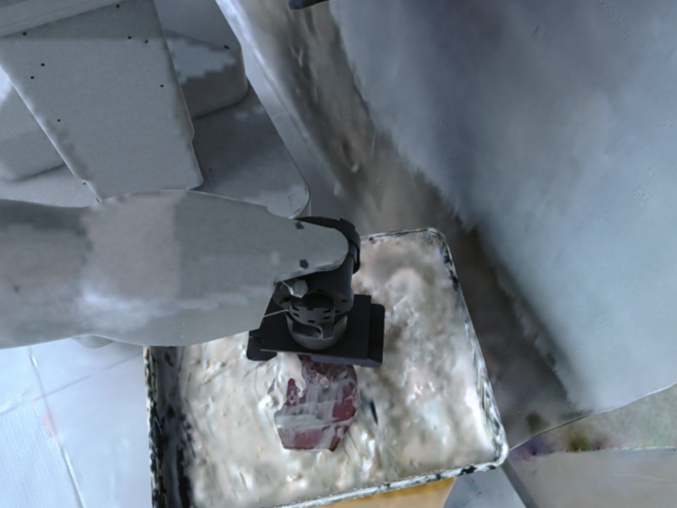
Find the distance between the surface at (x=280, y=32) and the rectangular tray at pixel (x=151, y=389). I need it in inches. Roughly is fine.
33 inches.
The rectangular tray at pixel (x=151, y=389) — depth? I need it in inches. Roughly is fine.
24 inches.
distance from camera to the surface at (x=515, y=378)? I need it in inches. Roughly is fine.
32 inches.
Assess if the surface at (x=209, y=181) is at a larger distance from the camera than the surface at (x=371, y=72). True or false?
True.
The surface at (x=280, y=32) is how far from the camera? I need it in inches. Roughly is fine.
47 inches.
